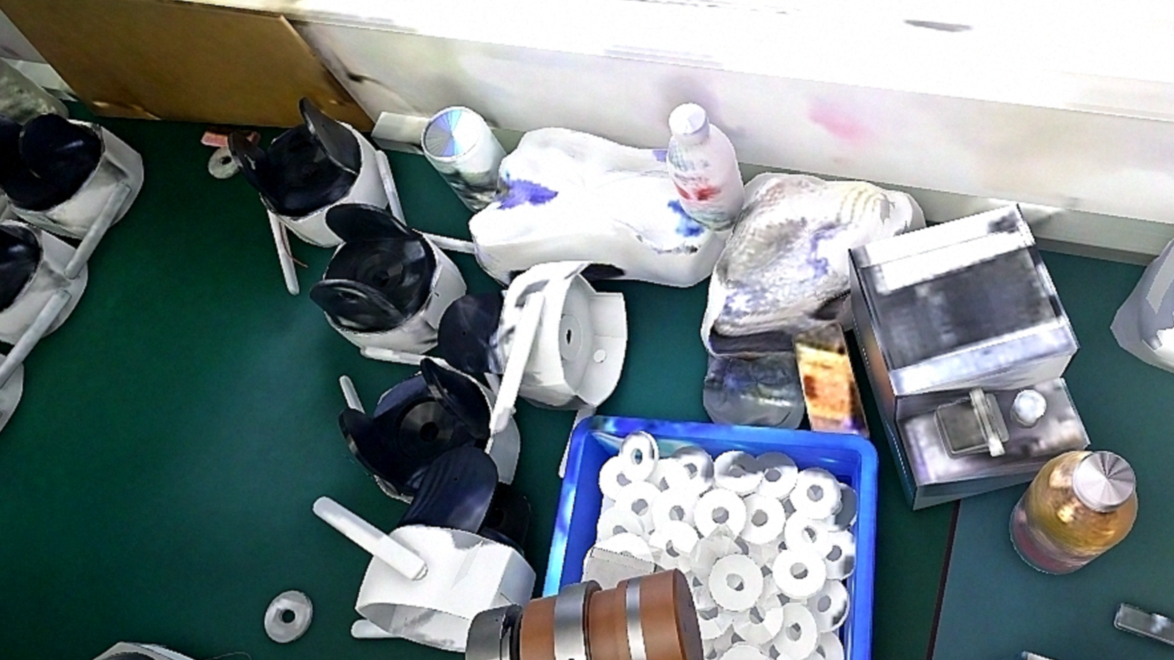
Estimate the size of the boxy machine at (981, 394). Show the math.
Actual size ~ 21.8 cm
Edge pixels: (936, 225), (1006, 486)
Apparent size = sqrt((1006 - 936)**2 + (486 - 225)**2) = 270 px
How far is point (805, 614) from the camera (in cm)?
69.0
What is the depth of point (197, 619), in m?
0.829
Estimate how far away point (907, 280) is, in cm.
68.5
